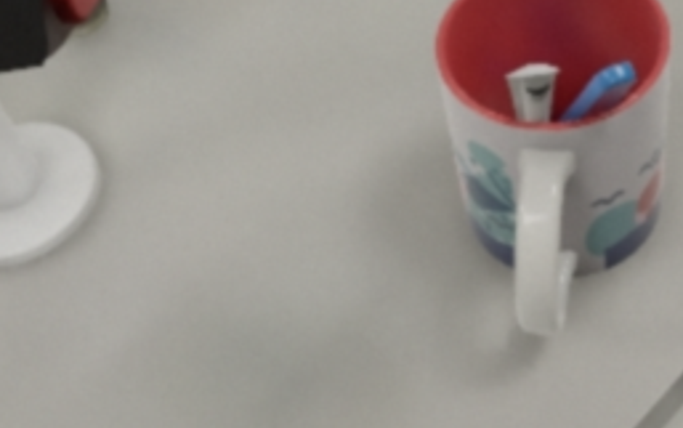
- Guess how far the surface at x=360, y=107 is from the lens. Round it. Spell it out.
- Fifty-two centimetres.
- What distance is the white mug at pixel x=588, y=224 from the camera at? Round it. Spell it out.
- Forty-one centimetres.
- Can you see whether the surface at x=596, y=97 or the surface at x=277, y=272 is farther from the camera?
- The surface at x=277, y=272.
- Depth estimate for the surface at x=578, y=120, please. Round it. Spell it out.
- Thirty-seven centimetres.
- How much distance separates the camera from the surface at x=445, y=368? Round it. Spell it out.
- Forty-four centimetres.
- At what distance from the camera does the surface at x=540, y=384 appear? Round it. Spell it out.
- Forty-two centimetres.
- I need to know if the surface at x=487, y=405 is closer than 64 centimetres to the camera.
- Yes.
